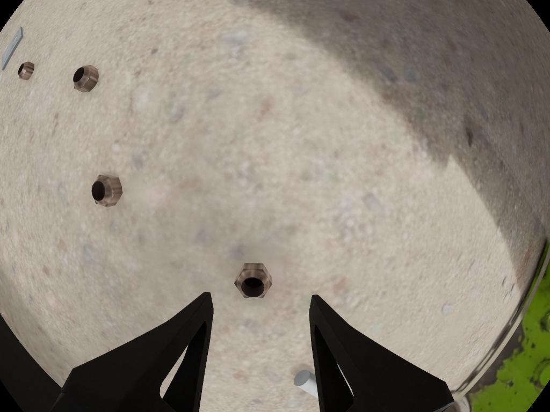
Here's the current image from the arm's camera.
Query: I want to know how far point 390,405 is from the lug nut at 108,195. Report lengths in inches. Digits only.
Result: 6.3
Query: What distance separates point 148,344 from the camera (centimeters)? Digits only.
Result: 5.0
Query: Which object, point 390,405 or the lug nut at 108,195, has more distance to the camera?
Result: lug nut at 108,195
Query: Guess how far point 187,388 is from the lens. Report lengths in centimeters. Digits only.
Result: 6.6
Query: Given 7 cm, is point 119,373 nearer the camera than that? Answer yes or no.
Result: Yes
